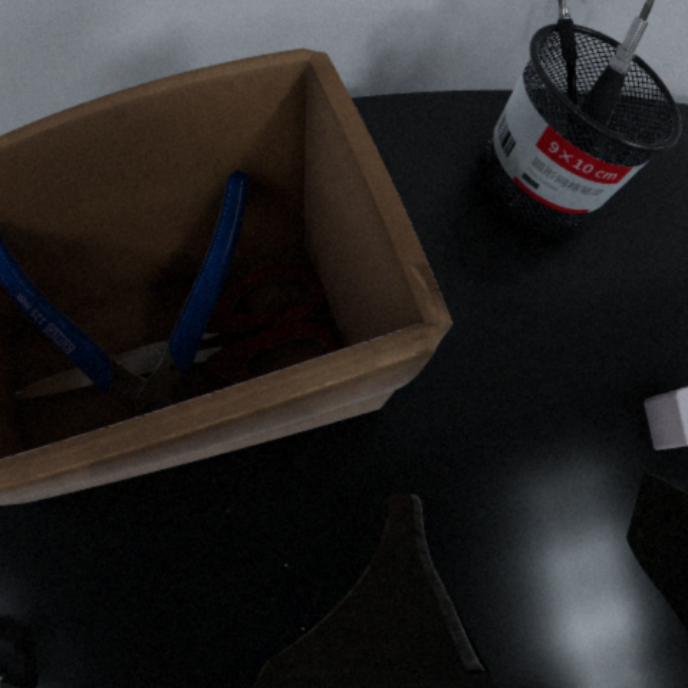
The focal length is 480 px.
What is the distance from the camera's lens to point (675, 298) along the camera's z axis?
0.891 ft

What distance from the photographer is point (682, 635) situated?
0.687ft

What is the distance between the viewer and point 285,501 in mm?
221

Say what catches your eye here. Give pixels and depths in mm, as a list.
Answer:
- red handled scissors (293, 329): 231 mm
- white block (680, 414): 217 mm
- blue handled cutting pliers (39, 310): 162 mm
- black mesh pen holder (522, 164): 232 mm
- black screwdriver (605, 95): 194 mm

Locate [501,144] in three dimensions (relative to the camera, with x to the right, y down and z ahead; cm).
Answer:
(8.7, -11.2, 24.2)

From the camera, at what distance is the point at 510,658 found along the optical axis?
20.4 centimetres

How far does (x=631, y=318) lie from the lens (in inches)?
10.38

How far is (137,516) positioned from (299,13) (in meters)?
0.30

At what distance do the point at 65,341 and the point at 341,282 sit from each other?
0.12m

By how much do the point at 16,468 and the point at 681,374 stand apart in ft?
1.11

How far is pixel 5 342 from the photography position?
0.22 meters

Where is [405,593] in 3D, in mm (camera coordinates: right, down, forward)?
(9, 36, 61)

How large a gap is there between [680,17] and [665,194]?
164mm

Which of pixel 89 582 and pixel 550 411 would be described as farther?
pixel 550 411

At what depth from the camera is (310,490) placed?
0.22 meters

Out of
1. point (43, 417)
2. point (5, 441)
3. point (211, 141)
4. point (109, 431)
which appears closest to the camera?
point (109, 431)

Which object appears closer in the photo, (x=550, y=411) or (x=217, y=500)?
(x=217, y=500)

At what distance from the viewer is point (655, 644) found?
208 millimetres
